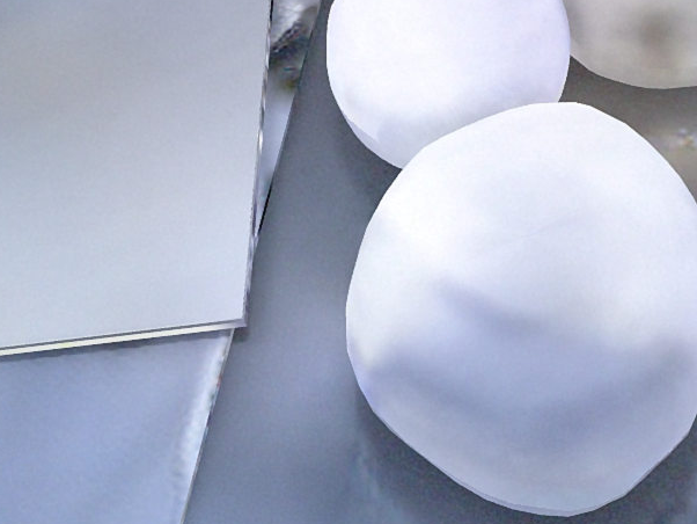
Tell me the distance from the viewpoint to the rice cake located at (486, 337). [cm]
17.4
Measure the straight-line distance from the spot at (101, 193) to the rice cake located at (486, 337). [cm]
16.1
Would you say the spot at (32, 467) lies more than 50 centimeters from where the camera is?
no
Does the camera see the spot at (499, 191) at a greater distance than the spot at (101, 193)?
no
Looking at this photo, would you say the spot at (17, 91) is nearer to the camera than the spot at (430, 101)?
no
